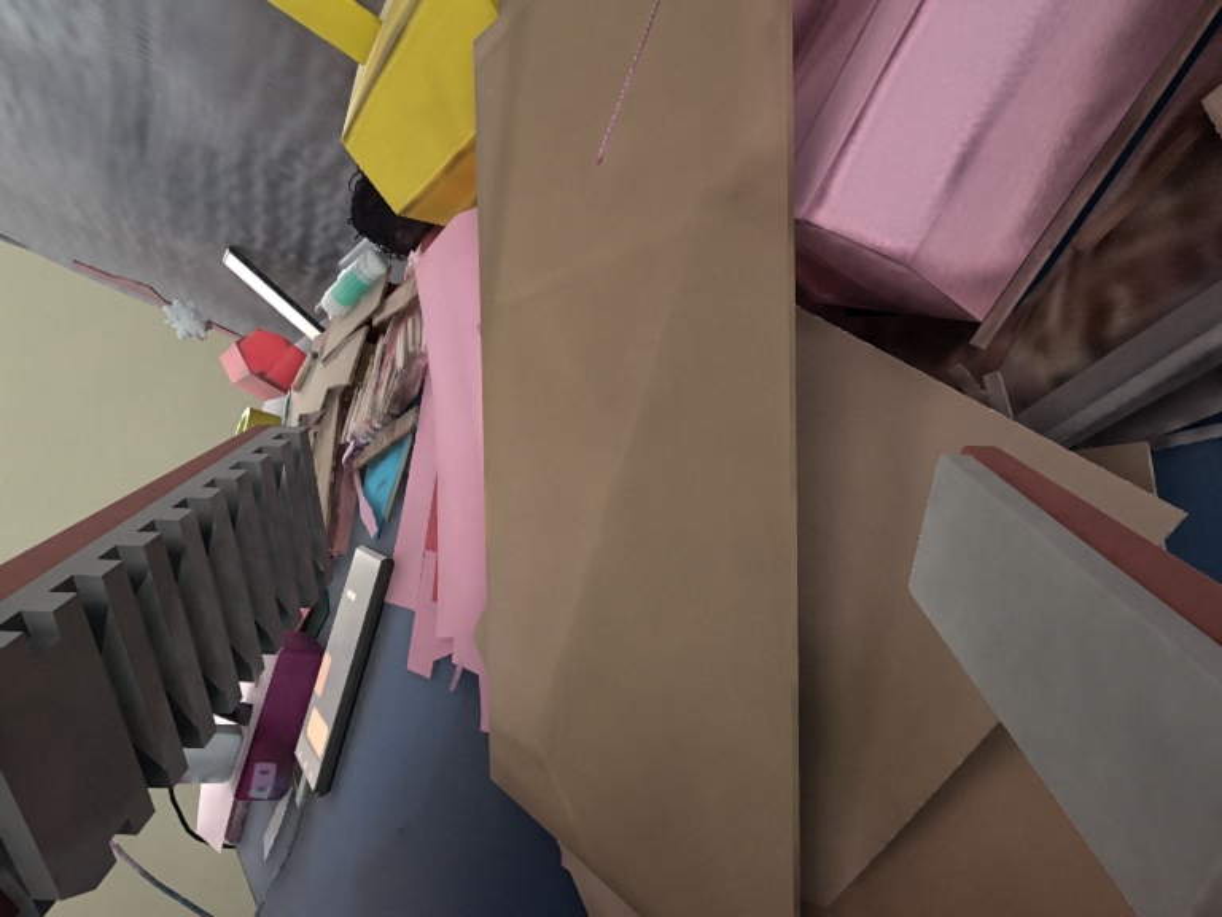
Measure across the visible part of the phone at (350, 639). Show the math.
Physical size ≈ 16.1 cm
Endpoints: (309, 783), (377, 550)
Size in the image = √((377 − 309)² + (783 − 550)²) = 243 px
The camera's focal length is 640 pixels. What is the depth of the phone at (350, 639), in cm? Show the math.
Distance from the camera = focal length × physical size / size in the image = 640 × 16.1 / 243 = 42.4 cm
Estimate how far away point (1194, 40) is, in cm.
13.8
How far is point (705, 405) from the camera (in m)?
0.17
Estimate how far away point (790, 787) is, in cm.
14.8
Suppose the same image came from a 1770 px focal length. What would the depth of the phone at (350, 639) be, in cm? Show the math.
Distance from the camera = focal length × physical size / size in the image = 1770 × 16.1 / 243 = 117.3 cm
